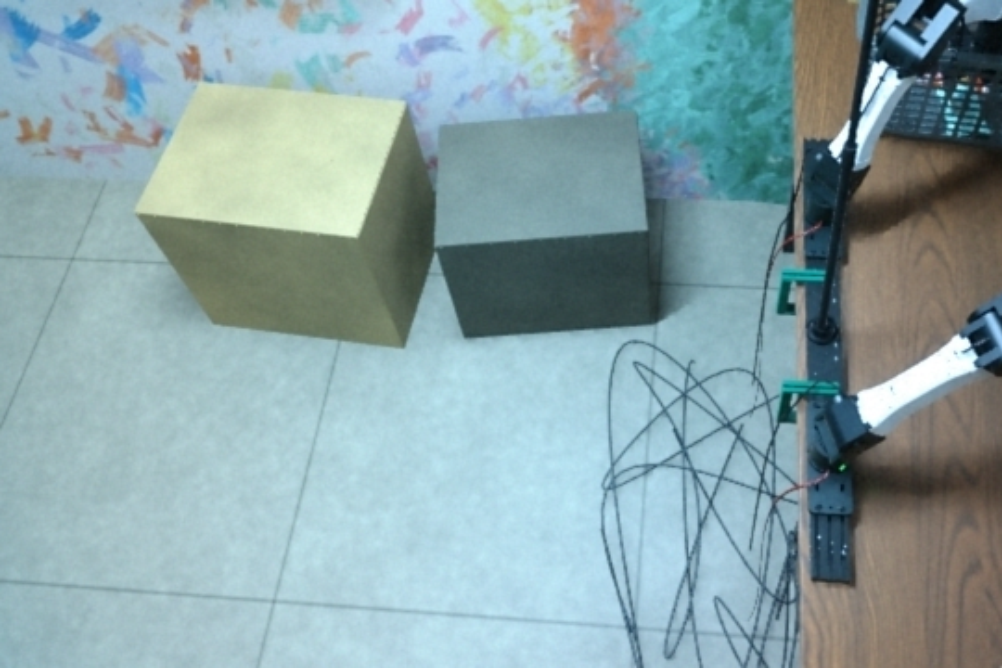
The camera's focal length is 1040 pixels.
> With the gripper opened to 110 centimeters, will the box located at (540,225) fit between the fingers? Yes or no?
yes
